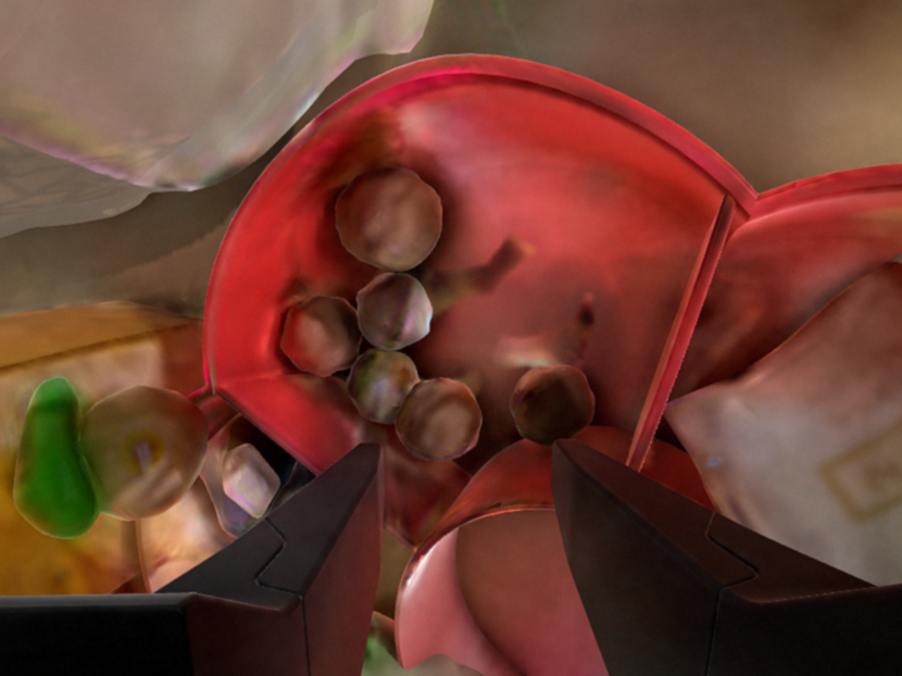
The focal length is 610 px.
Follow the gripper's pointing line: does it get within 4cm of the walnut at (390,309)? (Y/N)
Y.
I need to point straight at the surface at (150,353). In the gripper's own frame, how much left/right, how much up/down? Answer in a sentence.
To center the surface at (150,353) on the tool axis, the gripper moves 10.0cm to the left and 1.2cm down.
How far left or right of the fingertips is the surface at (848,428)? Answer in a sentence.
The sideways correction needed to align the end effector with the surface at (848,428) is 7.9cm to the right.
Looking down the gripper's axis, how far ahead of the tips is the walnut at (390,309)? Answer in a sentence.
Looking down the gripper's axis, the fingertips are behind the walnut at (390,309) by 6.7cm.
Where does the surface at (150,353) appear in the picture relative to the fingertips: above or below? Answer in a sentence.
The surface at (150,353) appears above the fingertips in the picture.
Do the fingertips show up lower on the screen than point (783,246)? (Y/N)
Y.
